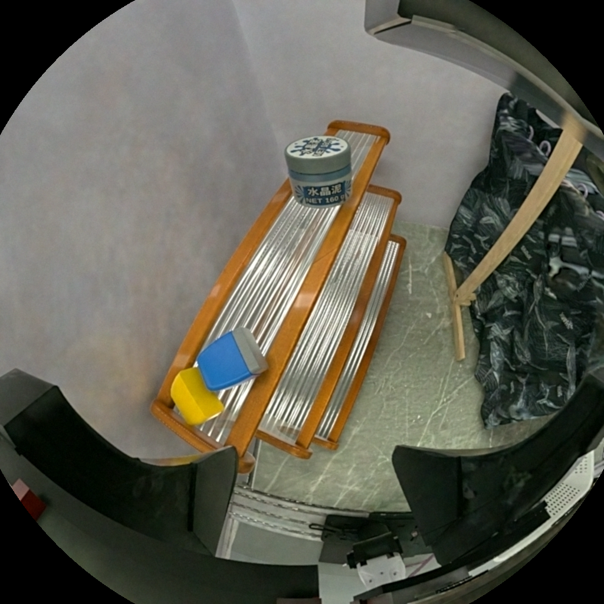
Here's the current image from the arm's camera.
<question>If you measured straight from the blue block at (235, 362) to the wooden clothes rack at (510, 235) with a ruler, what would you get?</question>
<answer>approx 15.6 inches</answer>
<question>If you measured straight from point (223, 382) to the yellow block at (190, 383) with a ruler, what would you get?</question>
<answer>approx 1.2 inches</answer>
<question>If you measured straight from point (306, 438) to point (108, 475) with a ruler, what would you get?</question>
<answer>approx 11.6 inches</answer>
